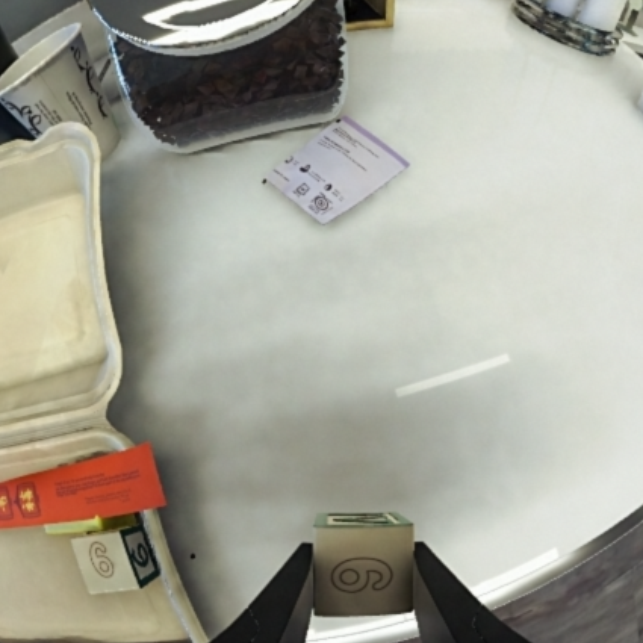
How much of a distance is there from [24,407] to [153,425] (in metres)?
0.075

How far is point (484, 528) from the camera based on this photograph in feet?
0.468

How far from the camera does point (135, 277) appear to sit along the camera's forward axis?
210 millimetres

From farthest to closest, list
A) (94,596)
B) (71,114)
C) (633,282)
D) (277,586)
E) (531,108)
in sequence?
1. (531,108)
2. (71,114)
3. (633,282)
4. (94,596)
5. (277,586)

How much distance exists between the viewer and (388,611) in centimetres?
8.2

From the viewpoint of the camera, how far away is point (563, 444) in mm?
151

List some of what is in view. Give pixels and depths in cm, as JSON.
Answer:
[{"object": "small cube", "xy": [108, 559], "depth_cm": 12.2}, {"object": "small packet", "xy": [318, 168], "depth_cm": 21.8}]

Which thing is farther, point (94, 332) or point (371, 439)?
point (94, 332)

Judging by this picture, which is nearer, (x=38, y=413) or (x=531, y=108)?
(x=38, y=413)

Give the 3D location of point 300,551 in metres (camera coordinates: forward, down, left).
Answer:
(0.093, 0.068, 0.008)

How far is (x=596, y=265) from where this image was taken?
0.595 feet

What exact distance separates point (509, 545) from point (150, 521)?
0.168 metres

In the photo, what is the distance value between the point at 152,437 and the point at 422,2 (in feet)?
1.788

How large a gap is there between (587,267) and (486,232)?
0.073 m

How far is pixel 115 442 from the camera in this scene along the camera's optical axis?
145 mm

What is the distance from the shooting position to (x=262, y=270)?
0.663 feet

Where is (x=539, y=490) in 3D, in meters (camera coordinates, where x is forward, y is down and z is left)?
(0.145, 0.088, -0.107)

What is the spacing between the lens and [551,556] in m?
0.131
